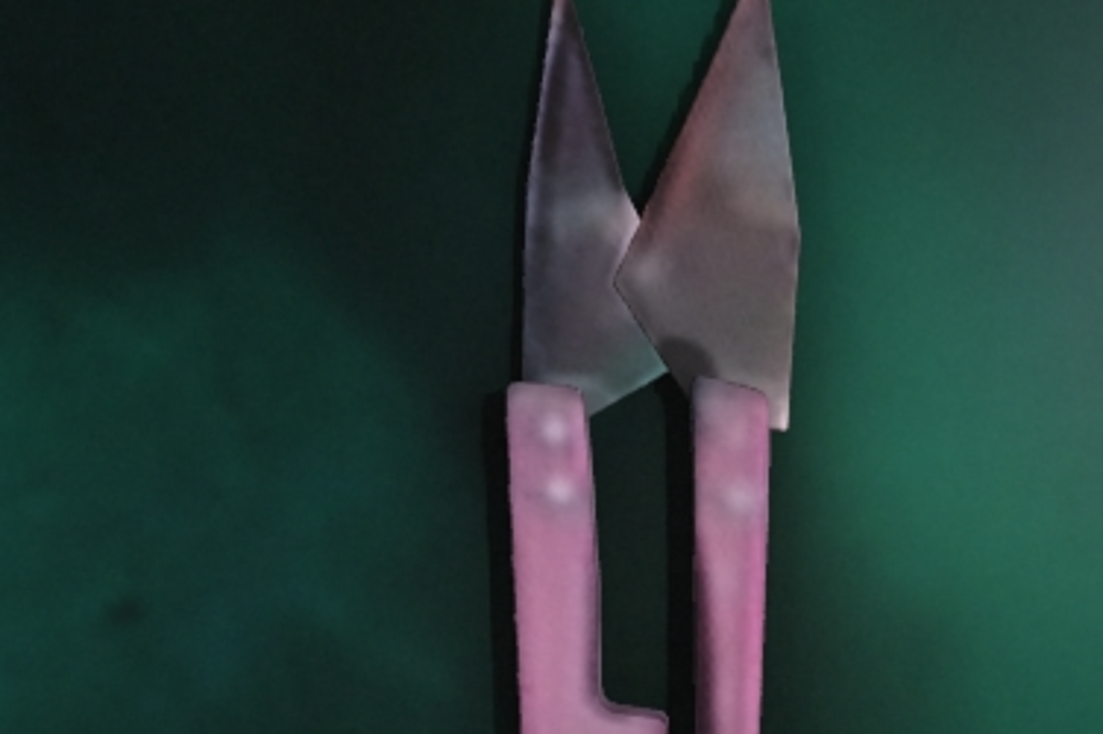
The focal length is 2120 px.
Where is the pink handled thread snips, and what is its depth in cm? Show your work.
Location: (655, 295)
Endpoints: (513, 566), (765, 577)
Size in the image = sqrt((765 - 513)^2 + (577 - 566)^2) = 252 px
Physical size: about 2.4 cm
Distance = focal length * physical size / size in the image = 2120 * 2.4 / 252 = 20.2 cm
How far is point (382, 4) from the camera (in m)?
0.212
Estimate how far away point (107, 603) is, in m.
0.213
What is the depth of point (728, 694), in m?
0.205
